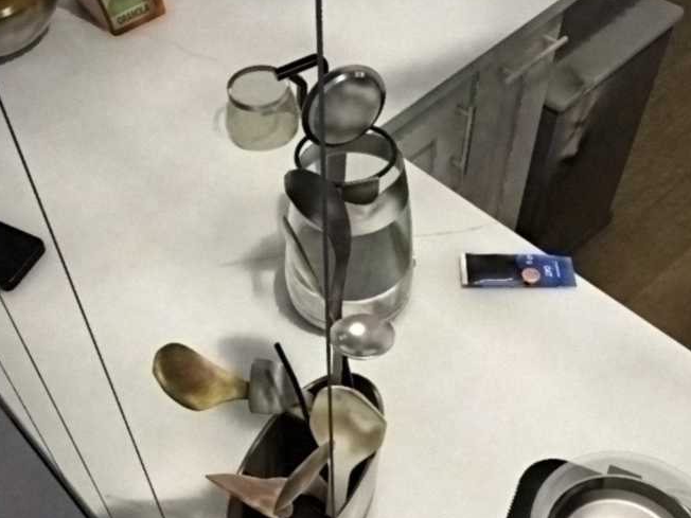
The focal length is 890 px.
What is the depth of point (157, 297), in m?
1.153
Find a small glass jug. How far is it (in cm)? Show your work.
Pixel: (276, 119)
Opposite edges: (266, 65), (282, 146)
Span in the image = √((282 − 266)² + (146 − 65)²) = 83 px
Real span ≈ 11.7 cm
Distance from the camera = focal length × real span / span in the image = 890 × 11.7 / 83 = 125.5 cm
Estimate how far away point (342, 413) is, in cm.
84.1
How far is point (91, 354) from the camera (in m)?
1.109
